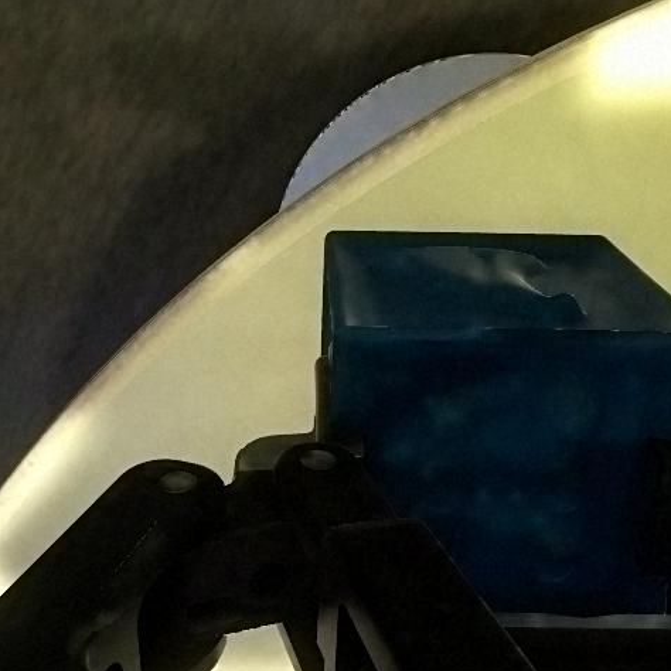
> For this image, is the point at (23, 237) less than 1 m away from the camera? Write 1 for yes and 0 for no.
0
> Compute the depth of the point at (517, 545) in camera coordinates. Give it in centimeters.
around 14.8 cm
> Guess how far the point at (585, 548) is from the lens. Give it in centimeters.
around 14.8 cm
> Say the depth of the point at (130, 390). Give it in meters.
around 0.276 m
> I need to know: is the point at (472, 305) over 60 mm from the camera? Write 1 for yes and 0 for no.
1
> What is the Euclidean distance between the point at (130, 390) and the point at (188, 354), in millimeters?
around 21 mm
